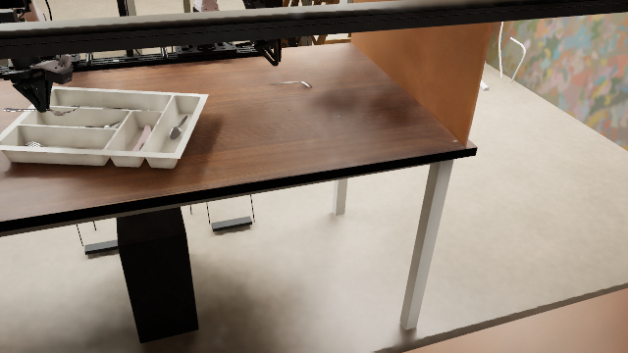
Is point (312, 124) more than 0.93 m from where the picture was taken?
Options: Yes | No
-> Yes
How far away from the viewer does point (78, 143) sit?
Options: 1.2 m | 0.7 m
-> 1.2 m
Tell me the distance from the viewpoint to point (252, 82).
Options: 10.0 m | 1.6 m | 3.0 m | 5.4 m
-> 1.6 m
Which one is deeper in the image, point (82, 185) or point (336, 54)?
Options: point (336, 54) | point (82, 185)
-> point (336, 54)
Point (277, 144) and point (252, 82): distance?
Options: 0.8 m | 0.4 m
-> 0.4 m
Any idea how far point (336, 54) is from point (78, 143)?
Options: 0.3 m | 0.9 m | 1.8 m | 0.5 m
-> 0.9 m
Could you check if point (388, 121) is closer to the camera than 0.8 m?
Options: Yes | No
-> No
In this picture, how far from the camera is point (277, 144)?
Options: 9.5 m | 1.3 m | 4.9 m | 2.5 m
-> 1.3 m
